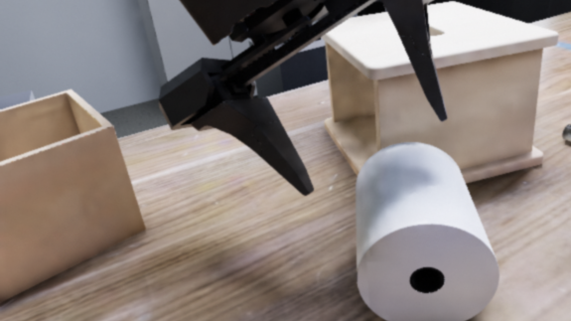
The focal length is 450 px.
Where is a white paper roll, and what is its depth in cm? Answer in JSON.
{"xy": [450, 265], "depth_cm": 21.9}
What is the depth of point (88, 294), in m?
0.29
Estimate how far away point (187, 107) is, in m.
0.26
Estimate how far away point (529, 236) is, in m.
0.30
